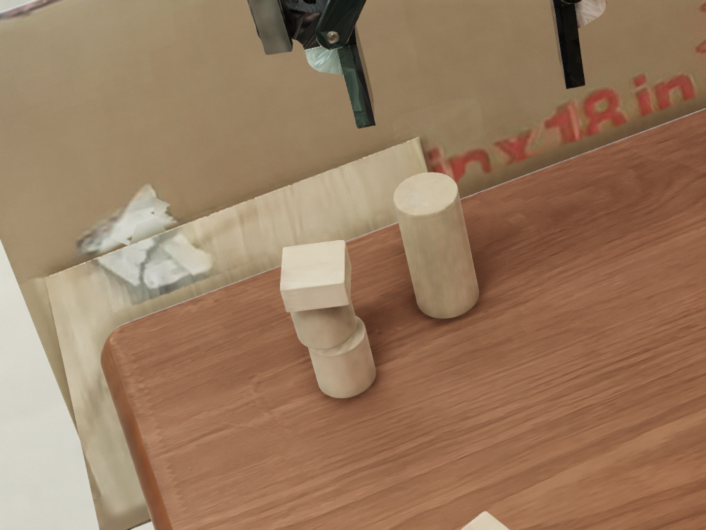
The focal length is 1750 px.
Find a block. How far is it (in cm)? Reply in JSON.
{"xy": [318, 265], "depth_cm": 79.4}
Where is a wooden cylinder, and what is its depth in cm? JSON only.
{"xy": [446, 253], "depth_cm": 84.1}
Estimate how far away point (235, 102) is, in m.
0.894
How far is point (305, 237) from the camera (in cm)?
93.1
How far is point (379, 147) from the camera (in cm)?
92.5
